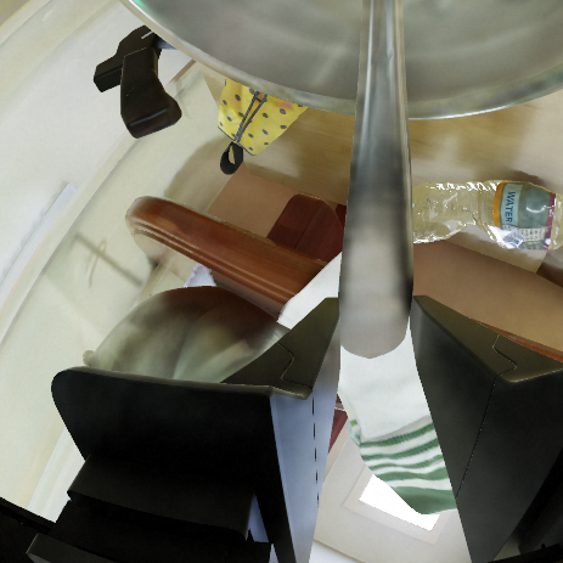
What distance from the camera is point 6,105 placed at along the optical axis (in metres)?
1.108

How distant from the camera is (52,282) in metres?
0.582

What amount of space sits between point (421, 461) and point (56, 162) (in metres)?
1.711

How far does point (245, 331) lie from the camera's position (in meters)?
0.307

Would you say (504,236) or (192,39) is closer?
(192,39)

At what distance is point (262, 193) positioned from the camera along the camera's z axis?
526 millimetres

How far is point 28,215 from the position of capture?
139.9 centimetres

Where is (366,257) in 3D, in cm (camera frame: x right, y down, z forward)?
(2.2, -0.6, 9.6)

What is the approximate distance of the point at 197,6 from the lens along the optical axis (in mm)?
135

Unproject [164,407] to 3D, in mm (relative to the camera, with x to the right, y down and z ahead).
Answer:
(-13, 14, 39)

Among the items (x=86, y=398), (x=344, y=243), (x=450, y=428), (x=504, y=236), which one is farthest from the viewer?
(x=504, y=236)

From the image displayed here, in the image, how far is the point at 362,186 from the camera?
0.282 feet

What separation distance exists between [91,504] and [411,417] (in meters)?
0.265

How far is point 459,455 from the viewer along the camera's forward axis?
0.069m

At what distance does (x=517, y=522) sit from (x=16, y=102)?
5.562 feet

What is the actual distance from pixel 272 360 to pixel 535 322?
1.376ft
